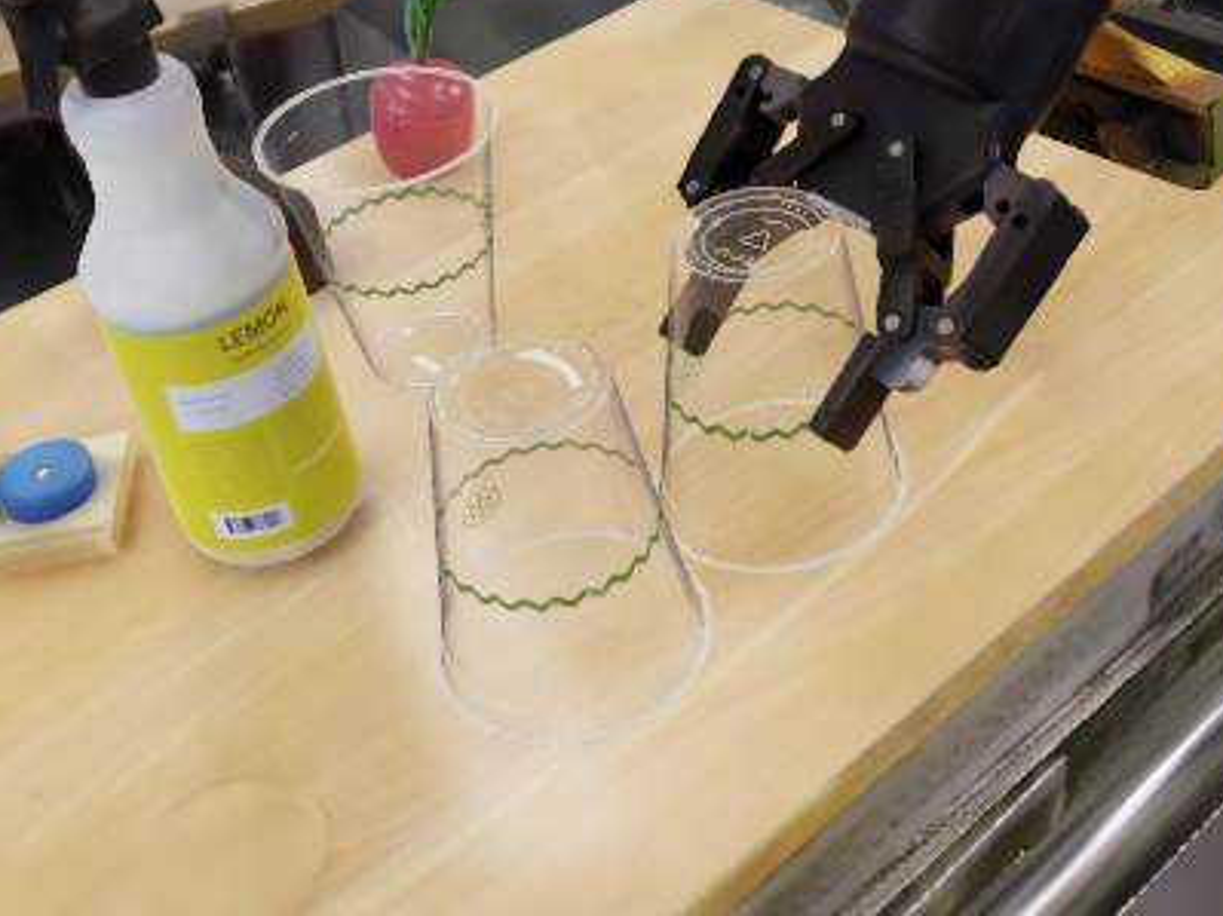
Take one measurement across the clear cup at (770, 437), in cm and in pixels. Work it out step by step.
True span ≈ 12.8 cm
Edges: (706, 199), (805, 567)
Apparent span = √((805 − 706)² + (567 − 199)²) = 381 px
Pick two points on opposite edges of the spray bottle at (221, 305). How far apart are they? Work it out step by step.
True span ≈ 6.6 cm
Edges: (107, 342), (303, 280)
Apparent span = √((303 − 107)² + (342 − 280)²) = 206 px
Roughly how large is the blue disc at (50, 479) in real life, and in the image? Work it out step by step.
True span ≈ 3.6 cm
Edges: (0, 504), (91, 459)
Apparent span = √((91 − 0)² + (504 − 459)²) = 102 px
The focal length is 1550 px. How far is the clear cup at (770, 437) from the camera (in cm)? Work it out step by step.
Distance = focal length × true span / apparent span = 1550 × 12.8 / 381 = 52.1 cm
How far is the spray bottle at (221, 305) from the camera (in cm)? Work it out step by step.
Distance = focal length × true span / apparent span = 1550 × 6.6 / 206 = 49.7 cm
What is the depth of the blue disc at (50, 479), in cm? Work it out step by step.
Distance = focal length × true span / apparent span = 1550 × 3.6 / 102 = 54.7 cm
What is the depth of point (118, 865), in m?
0.469
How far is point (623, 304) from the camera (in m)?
0.662
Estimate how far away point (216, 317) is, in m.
0.493
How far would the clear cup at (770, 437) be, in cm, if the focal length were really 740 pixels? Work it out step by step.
Distance = focal length × true span / apparent span = 740 × 12.8 / 381 = 24.9 cm
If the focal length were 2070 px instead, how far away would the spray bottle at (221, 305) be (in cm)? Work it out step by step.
Distance = focal length × true span / apparent span = 2070 × 6.6 / 206 = 66.3 cm
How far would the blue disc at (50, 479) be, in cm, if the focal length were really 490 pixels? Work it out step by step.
Distance = focal length × true span / apparent span = 490 × 3.6 / 102 = 17.3 cm
